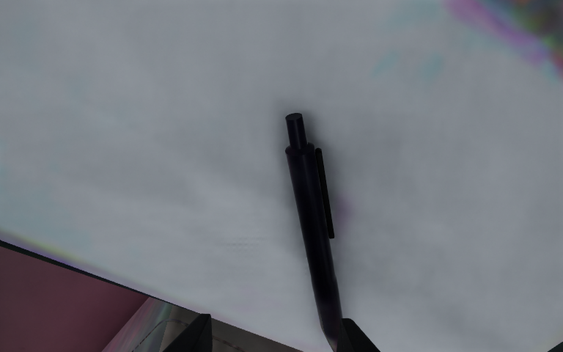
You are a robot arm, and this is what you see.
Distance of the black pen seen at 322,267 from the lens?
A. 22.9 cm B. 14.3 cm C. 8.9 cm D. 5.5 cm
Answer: B
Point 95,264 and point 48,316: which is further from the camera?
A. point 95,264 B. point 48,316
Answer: B
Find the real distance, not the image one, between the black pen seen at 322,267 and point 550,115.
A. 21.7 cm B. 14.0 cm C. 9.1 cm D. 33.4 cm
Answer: C
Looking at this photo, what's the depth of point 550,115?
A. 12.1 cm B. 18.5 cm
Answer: A
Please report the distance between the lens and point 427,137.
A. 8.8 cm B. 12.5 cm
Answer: B
